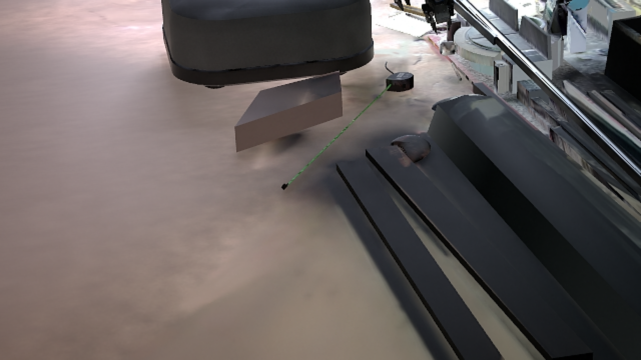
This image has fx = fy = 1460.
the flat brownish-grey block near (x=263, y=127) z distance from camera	3.92 m
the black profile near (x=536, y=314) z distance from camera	3.03 m
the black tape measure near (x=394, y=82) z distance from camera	4.22 m
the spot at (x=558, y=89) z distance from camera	3.89 m
